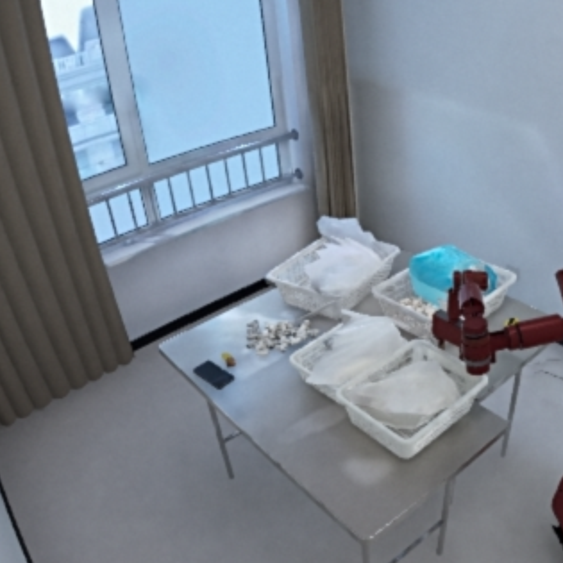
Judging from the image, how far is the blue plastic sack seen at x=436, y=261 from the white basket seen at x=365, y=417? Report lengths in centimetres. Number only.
79

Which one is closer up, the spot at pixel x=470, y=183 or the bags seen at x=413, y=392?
bags seen at x=413, y=392

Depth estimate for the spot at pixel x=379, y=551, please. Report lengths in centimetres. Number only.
201

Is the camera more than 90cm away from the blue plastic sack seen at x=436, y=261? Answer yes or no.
yes

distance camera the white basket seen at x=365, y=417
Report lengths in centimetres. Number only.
150

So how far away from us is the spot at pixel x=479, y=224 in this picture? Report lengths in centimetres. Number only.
323

